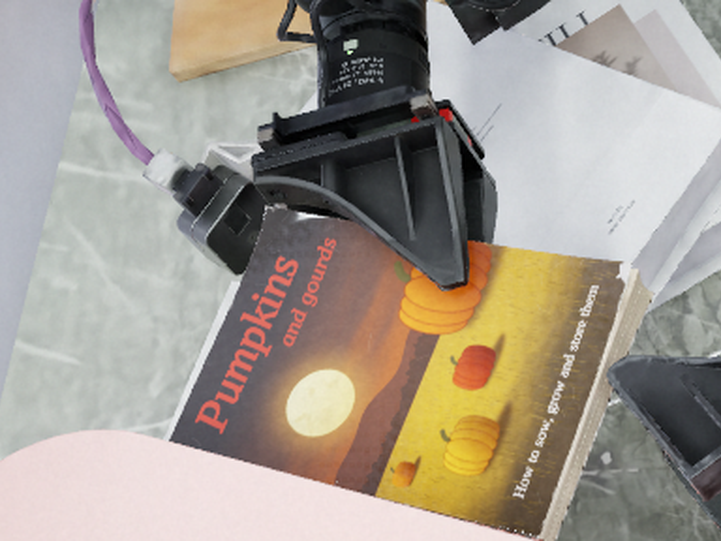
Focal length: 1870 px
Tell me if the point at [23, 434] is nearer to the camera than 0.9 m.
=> nope
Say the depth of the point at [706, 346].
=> 1.10 m or so.
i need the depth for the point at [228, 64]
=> Depth: 1.37 m.
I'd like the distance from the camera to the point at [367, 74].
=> Maybe 0.92 m.
